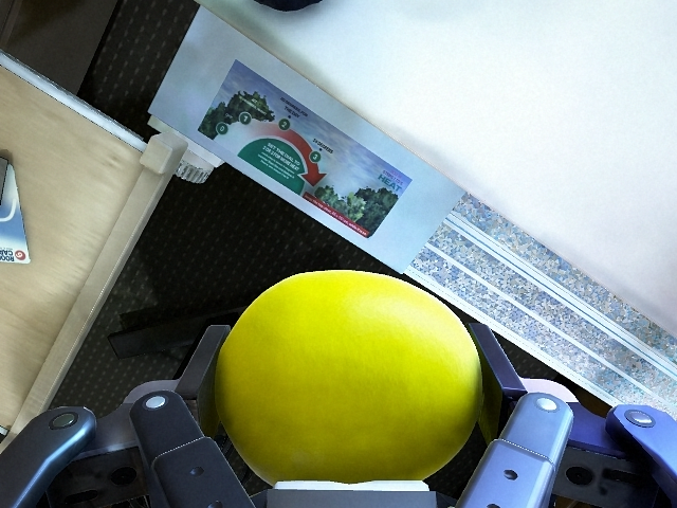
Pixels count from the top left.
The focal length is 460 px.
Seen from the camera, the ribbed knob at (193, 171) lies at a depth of 19 in.
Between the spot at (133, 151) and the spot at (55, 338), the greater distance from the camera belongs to the spot at (55, 338).
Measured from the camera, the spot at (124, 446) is 4 in away.
